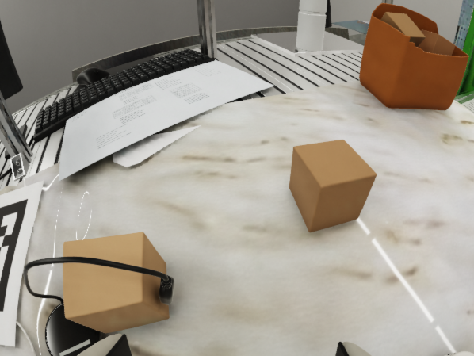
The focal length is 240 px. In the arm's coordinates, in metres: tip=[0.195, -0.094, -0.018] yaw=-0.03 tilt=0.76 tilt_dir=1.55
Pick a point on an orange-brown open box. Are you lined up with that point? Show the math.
Orange-brown open box: pixel (392, 49)
Where the gripper would land if lowered straight down: (240, 351)
Gap right in the picture ≈ 0.237 m
Gap up in the picture ≈ 0.354 m
Picture right, in the arm's axes = (cos(yaw), sin(yaw)) = (cos(-0.03), sin(-0.03)) = (1.000, -0.030)
Picture up, in the arm's axes = (-sin(yaw), cos(yaw)) = (0.030, 1.000)
Move = gap right * picture right + gap up * picture up = 0.237 * (1.000, -0.030) + 0.354 * (0.030, 1.000) = (0.248, 0.347) m
New position = tip + move = (0.195, -0.094) + (0.248, 0.347) = (0.443, 0.253) m
Distance to move = sqrt(0.248^2 + 0.347^2) = 0.427 m
Lined up (within 0.02 m)? 0.427 >= 0.02, so no
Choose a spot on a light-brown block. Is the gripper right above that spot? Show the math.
Light-brown block: pixel (338, 181)
Where the gripper would land if lowered straight down: (240, 351)
Gap right in the picture ≈ 0.073 m
Gap up in the picture ≈ 0.108 m
Picture right, in the arm's axes = (cos(yaw), sin(yaw)) = (cos(-0.03), sin(-0.03)) = (1.000, -0.030)
Picture up, in the arm's axes = (-sin(yaw), cos(yaw)) = (0.030, 1.000)
Move = gap right * picture right + gap up * picture up = 0.073 * (1.000, -0.030) + 0.108 * (0.030, 1.000) = (0.076, 0.106) m
New position = tip + move = (0.195, -0.094) + (0.076, 0.106) = (0.271, 0.012) m
Distance to move = sqrt(0.076^2 + 0.106^2) = 0.130 m
Lined up (within 0.02 m)? 0.130 >= 0.02, so no
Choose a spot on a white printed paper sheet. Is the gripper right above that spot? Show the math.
White printed paper sheet: pixel (116, 120)
Where the gripper would land if lowered straight down: (240, 351)
Gap right in the picture ≈ -0.199 m
Gap up in the picture ≈ 0.277 m
Picture right, in the arm's axes = (cos(yaw), sin(yaw)) = (cos(-0.03), sin(-0.03)) = (1.000, -0.030)
Picture up, in the arm's axes = (-sin(yaw), cos(yaw)) = (0.030, 1.000)
Move = gap right * picture right + gap up * picture up = -0.199 * (1.000, -0.030) + 0.277 * (0.030, 1.000) = (-0.191, 0.283) m
New position = tip + move = (0.195, -0.094) + (-0.191, 0.283) = (0.004, 0.189) m
Distance to move = sqrt((-0.191)^2 + 0.283^2) = 0.341 m
Lined up (within 0.02 m)? 0.341 >= 0.02, so no
